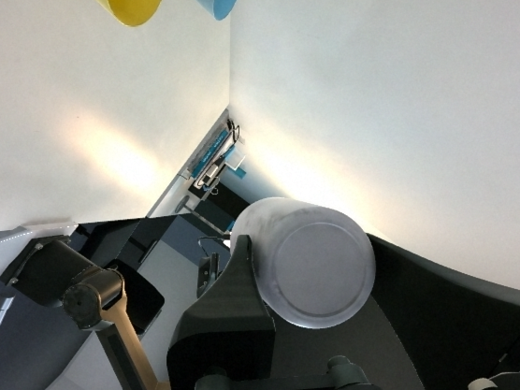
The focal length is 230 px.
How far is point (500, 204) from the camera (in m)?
0.503
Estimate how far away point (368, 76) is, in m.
0.436
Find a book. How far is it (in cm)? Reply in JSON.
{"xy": [214, 148], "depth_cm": 104.5}
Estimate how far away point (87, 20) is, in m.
0.260
